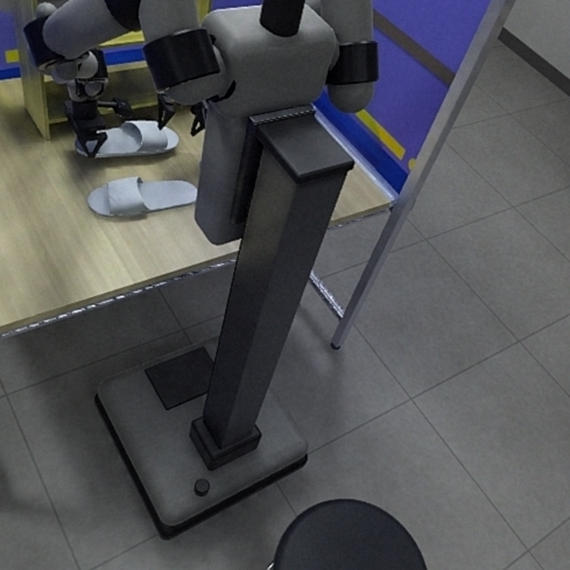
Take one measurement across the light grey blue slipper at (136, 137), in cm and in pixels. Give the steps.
True size ≈ 8.2 cm
Endpoints: (135, 121), (137, 154)
Apparent size = √((137 - 135)² + (154 - 121)²) = 33 px
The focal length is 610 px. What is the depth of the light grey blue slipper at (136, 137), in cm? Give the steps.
Depth = focal length · true size / apparent size = 610 · 8.2 / 33 = 151.6 cm
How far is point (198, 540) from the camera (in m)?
1.740
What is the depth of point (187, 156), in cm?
158.7
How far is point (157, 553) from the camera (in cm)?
169.6
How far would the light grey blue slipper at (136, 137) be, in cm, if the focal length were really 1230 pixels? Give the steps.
Depth = focal length · true size / apparent size = 1230 · 8.2 / 33 = 305.6 cm
